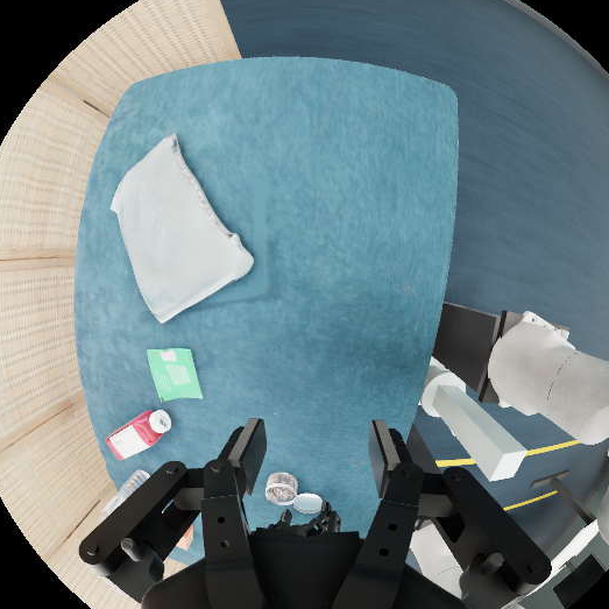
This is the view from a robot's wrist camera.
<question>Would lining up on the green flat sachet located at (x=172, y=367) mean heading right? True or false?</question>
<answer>False.</answer>
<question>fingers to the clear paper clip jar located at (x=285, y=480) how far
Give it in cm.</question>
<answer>roughly 36.8 cm</answer>
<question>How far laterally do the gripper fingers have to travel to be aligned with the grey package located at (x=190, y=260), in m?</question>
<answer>0.197 m left, roughly.</answer>
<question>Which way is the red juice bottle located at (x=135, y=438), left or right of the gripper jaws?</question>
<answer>Pretty sure it's left.</answer>
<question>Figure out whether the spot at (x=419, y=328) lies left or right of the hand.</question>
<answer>Right, no doubt.</answer>
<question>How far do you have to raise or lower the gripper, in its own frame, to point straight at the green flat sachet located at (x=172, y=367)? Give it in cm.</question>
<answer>Go 6.4 cm down.</answer>
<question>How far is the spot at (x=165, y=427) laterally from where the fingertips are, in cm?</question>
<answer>It's 28.5 cm left.</answer>
